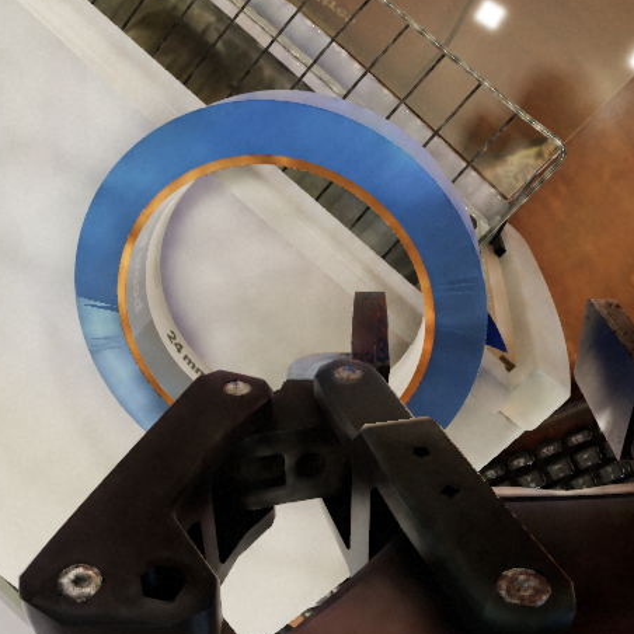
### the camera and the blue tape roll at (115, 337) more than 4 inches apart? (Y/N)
Y

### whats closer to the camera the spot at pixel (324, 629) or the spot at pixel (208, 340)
the spot at pixel (324, 629)

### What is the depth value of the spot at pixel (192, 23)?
14.0 inches

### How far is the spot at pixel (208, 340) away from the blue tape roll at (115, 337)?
1.3 inches

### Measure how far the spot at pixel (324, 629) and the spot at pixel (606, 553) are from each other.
1.5 inches

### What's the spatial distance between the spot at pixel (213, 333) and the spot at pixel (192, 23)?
8.2 inches

